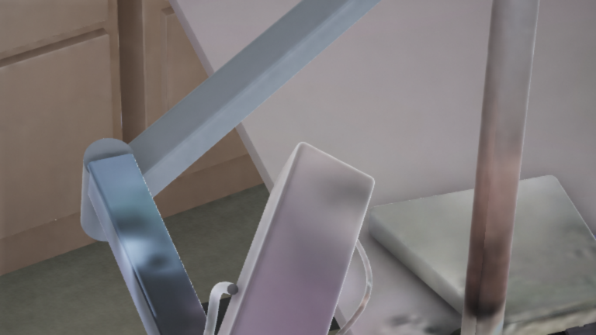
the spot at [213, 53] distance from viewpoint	1.80 m.
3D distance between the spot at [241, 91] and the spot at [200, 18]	0.80 m.
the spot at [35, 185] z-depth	2.45 m.
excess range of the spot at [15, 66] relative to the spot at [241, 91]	1.28 m.
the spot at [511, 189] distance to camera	1.40 m.
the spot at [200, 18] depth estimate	1.83 m.
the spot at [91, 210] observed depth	0.97 m.
